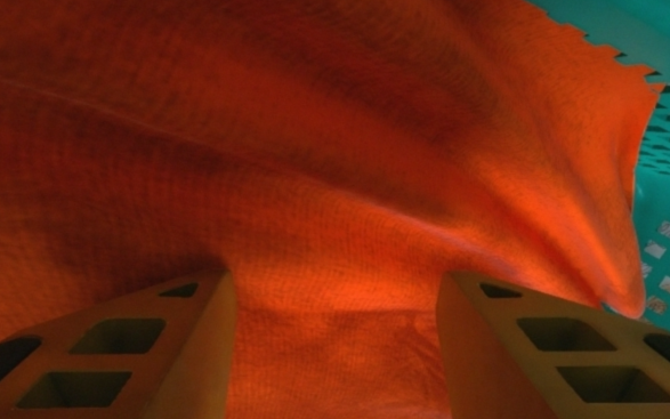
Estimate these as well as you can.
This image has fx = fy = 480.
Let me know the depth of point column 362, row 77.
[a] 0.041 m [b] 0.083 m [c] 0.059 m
b
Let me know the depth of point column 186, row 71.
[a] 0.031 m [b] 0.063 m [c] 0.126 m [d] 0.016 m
b
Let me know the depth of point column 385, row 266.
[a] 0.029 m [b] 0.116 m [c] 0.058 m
b
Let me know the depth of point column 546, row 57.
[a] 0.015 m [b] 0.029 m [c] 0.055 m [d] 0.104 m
d
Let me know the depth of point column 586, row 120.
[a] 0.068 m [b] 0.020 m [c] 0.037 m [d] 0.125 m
d
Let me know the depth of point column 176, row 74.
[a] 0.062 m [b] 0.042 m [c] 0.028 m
a
